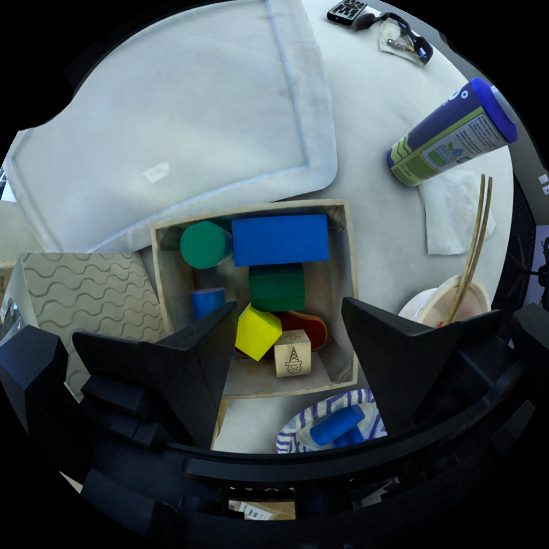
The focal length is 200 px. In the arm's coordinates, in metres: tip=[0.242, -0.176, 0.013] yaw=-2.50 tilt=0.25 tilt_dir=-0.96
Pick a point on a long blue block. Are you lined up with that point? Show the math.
Long blue block: at (262, 247)
Where the gripper would land: (286, 298)
Error right in the picture ≈ -0.014 m
Error up in the picture ≈ 0.034 m
Picture right, in the arm's axes = (cos(yaw), sin(yaw)) = (cos(-2.50), sin(-2.50)) = (-0.801, -0.598)
Picture up, in the arm's axes = (-sin(yaw), cos(yaw)) = (0.598, -0.801)
Move = error right · picture right + error up · picture up = -0.014 · (-0.801, -0.598) + 0.034 · (0.598, -0.801) = (0.032, -0.019) m
Target = tip + move = (0.242, -0.176) + (0.032, -0.019) = (0.274, -0.195) m
Distance to move = √(0.032² + (-0.019)²) = 0.037 m
Lined up (within 0.02 m)? 0.037 ≥ 0.02, so no
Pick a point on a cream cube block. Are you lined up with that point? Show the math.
Cream cube block: at (286, 356)
Where the gripper would land: (286, 298)
Error right in the picture ≈ -0.001 m
Error up in the picture ≈ -0.044 m
Picture right, in the arm's axes = (cos(yaw), sin(yaw)) = (cos(-2.50), sin(-2.50)) = (-0.801, -0.598)
Picture up, in the arm's axes = (-sin(yaw), cos(yaw)) = (0.598, -0.801)
Move = error right · picture right + error up · picture up = -0.001 · (-0.801, -0.598) + (-0.044) · (0.598, -0.801) = (-0.026, 0.036) m
Target = tip + move = (0.242, -0.176) + (-0.026, 0.036) = (0.216, -0.140) m
Distance to move = √((-0.026)² + 0.036²) = 0.044 m
Lined up (within 0.02 m)? 0.044 ≥ 0.02, so no
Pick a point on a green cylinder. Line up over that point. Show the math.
Green cylinder: at (212, 246)
Where the gripper would land: (286, 298)
Error right in the picture ≈ -0.044 m
Error up in the picture ≈ 0.037 m
Picture right, in the arm's axes = (cos(yaw), sin(yaw)) = (cos(-2.50), sin(-2.50)) = (-0.801, -0.598)
Picture up, in the arm's axes = (-sin(yaw), cos(yaw)) = (0.598, -0.801)
Move = error right · picture right + error up · picture up = -0.044 · (-0.801, -0.598) + 0.037 · (0.598, -0.801) = (0.057, -0.003) m
Target = tip + move = (0.242, -0.176) + (0.057, -0.003) = (0.299, -0.179) m
Distance to move = √(0.057² + (-0.003)²) = 0.057 m
Lined up already (within 0.02 m)? 0.057 ≥ 0.02, so no
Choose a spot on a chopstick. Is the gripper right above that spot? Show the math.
Chopstick: at (465, 274)
Where the gripper would land: (286, 298)
Error right in the picture ≈ 0.149 m
Error up in the picture ≈ 0.014 m
Picture right, in the arm's axes = (cos(yaw), sin(yaw)) = (cos(-2.50), sin(-2.50)) = (-0.801, -0.598)
Picture up, in the arm's axes = (-sin(yaw), cos(yaw)) = (0.598, -0.801)
Move = error right · picture right + error up · picture up = 0.149 · (-0.801, -0.598) + 0.014 · (0.598, -0.801) = (-0.111, -0.100) m
Target = tip + move = (0.242, -0.176) + (-0.111, -0.100) = (0.131, -0.276) m
Distance to move = √((-0.111)² + (-0.100)²) = 0.149 m
Lined up (within 0.02 m)? 0.149 ≥ 0.02, so no
